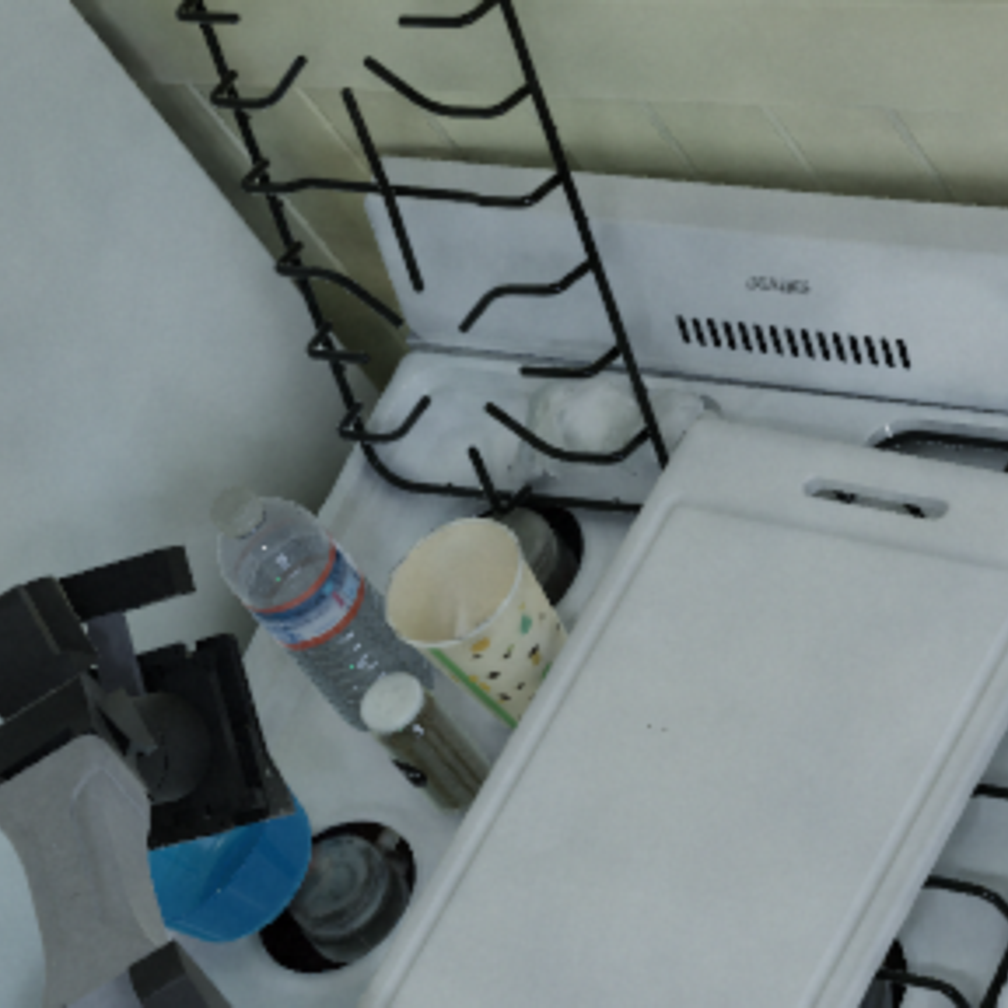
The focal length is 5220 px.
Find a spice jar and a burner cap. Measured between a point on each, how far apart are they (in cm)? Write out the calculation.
Spice jar: at (428, 768), depth: about 295.4 cm
Burner cap: at (334, 880), depth: about 298.6 cm
Offset in the image plane: about 8.4 cm
Depth offset = 298.6 - 295.4 = 3.2 cm
Total distance = sqrt(offset in the image plane^2 + depth offset^2) = sqrt(8.4^2 + 3.2^2) = 9.0 cm
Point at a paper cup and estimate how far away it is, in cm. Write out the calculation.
Pixel: (484, 589)
Edge pixels: (437, 667), (524, 563)
Apparent span = sqrt((524 - 437)^2 + (667 - 563)^2) = 136 px
Physical span: about 7.9 cm
Distance = focal length * physical span / apparent span = 5220 * 7.9 / 136 = 303.2 cm
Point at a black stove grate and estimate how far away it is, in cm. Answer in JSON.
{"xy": [190, 15], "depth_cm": 297.5}
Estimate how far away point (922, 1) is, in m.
2.734
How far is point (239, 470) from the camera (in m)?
3.179
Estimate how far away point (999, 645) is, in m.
2.772
